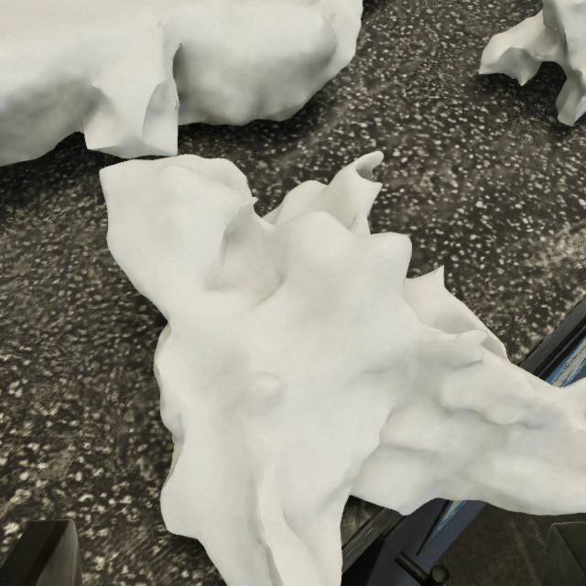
(1) Check if the spot at (576, 249) is closer to camera than the white crumpled paper at (349, 372). (Y/N)
Solution: N.
(2) When you look at this photo, can you tell me which of the two, the spot at (251, 314) or the spot at (110, 3), is positioned farther away from the camera that took it?
Solution: The spot at (110, 3).
(3) For this image, determine the depth of the spot at (324, 59). (in m)
Solution: 0.268 m.
(4) how far apart the white crumpled paper at (349, 372) and the spot at (324, 59)
(in m)
Solution: 0.149 m.
(5) Straight-line distance, the spot at (576, 249) to the spot at (226, 571)? (in m)
Solution: 0.184 m.
(6) how far away is the spot at (488, 5) from the spot at (304, 416)
(in m)
Solution: 0.296 m.
(7) need distance the spot at (251, 314) to the spot at (110, 3)
(in m)
Solution: 0.155 m.
(8) Who's farther from the camera here, the spot at (488, 5) or the spot at (304, 416)?
Solution: The spot at (488, 5).
